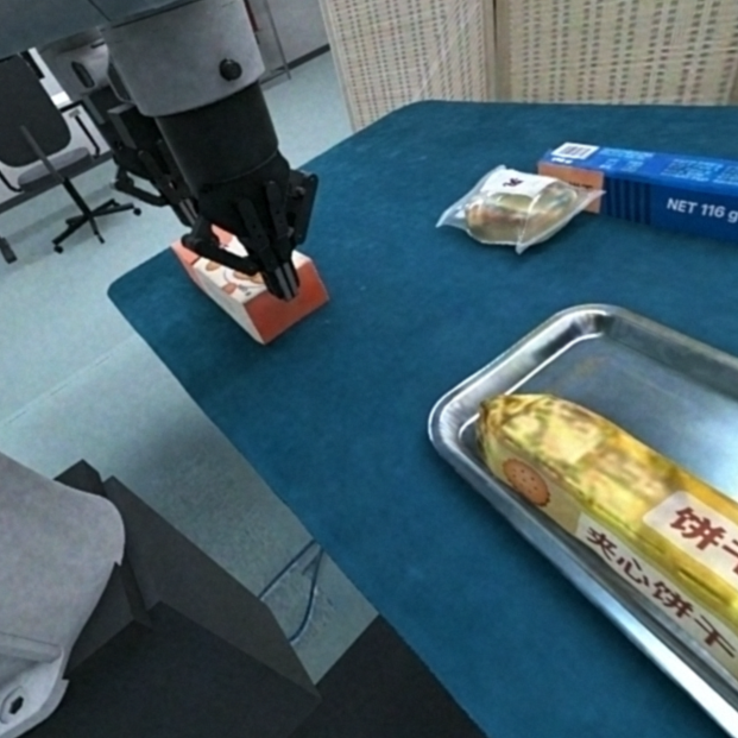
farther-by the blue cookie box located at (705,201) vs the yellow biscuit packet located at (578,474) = 16 centimetres
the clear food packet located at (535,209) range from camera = 43 centimetres
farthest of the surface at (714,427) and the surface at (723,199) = the surface at (723,199)
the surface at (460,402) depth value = 33 centimetres
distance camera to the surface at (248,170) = 30 centimetres
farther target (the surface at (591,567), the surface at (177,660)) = the surface at (177,660)
